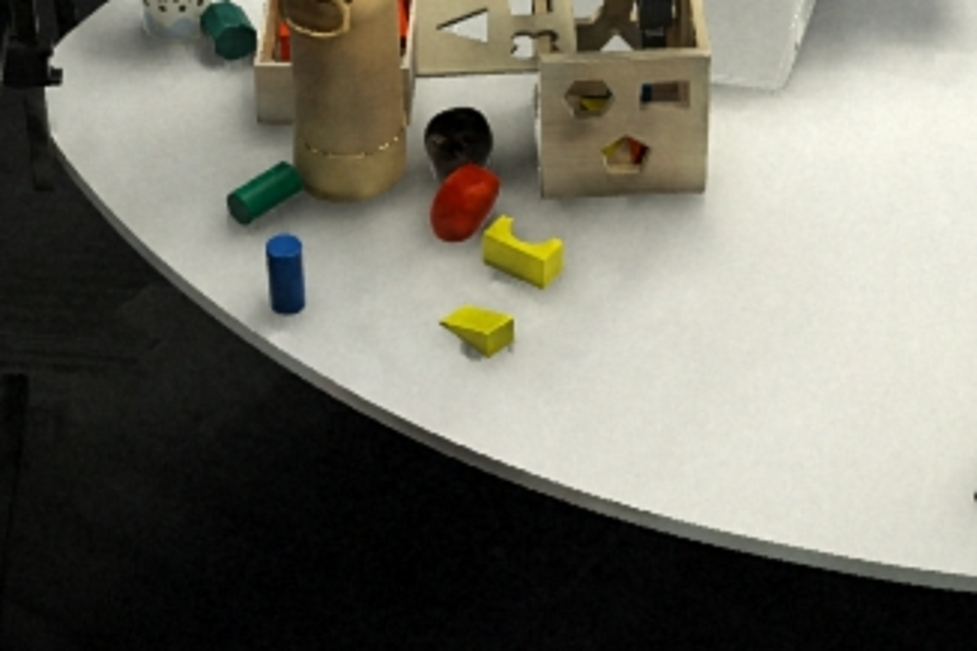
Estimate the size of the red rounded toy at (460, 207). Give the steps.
Physical size ≈ 6.8 cm
Edges: (444, 241), (481, 167)
Size in pixels = √((481 − 444)² + (241 − 167)²) = 83 px
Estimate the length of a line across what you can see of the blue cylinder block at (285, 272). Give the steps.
Physical size ≈ 6.9 cm
Edges: (285, 232), (285, 315)
Size in pixels = 315 − 232 = 83 px
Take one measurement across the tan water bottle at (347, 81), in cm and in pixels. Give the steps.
Physical size ≈ 9.1 cm
Edges: (292, 84), (403, 79)
Size in pixels = √((403 − 292)² + (84 − 79)²) = 111 px
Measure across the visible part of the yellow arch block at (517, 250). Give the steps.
Physical size ≈ 6.8 cm
Edges: (484, 235), (561, 270)
Size in pixels = √((561 − 484)² + (270 − 235)²) = 85 px
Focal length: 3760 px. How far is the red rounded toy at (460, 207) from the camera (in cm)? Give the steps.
Distance = focal length × physical size ÷ size in pixels = 3760 × 6.8 ÷ 83 = 308.0 cm
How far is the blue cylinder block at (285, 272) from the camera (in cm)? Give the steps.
Distance = focal length × physical size ÷ size in pixels = 3760 × 6.9 ÷ 83 = 312.6 cm
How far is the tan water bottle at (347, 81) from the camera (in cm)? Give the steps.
Distance = focal length × physical size ÷ size in pixels = 3760 × 9.1 ÷ 111 = 308.3 cm
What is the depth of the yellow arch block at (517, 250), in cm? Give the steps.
Distance = focal length × physical size ÷ size in pixels = 3760 × 6.8 ÷ 85 = 300.8 cm
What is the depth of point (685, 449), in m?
2.86
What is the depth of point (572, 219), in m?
3.09
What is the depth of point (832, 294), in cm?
299.3
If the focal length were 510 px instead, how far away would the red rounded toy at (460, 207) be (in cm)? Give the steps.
Distance = focal length × physical size ÷ size in pixels = 510 × 6.8 ÷ 83 = 41.8 cm
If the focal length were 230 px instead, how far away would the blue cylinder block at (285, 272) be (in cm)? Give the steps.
Distance = focal length × physical size ÷ size in pixels = 230 × 6.9 ÷ 83 = 19.1 cm
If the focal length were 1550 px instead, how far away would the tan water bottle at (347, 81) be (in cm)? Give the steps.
Distance = focal length × physical size ÷ size in pixels = 1550 × 9.1 ÷ 111 = 127.1 cm
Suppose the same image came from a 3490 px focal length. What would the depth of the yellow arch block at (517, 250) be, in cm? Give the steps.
Distance = focal length × physical size ÷ size in pixels = 3490 × 6.8 ÷ 85 = 279.2 cm
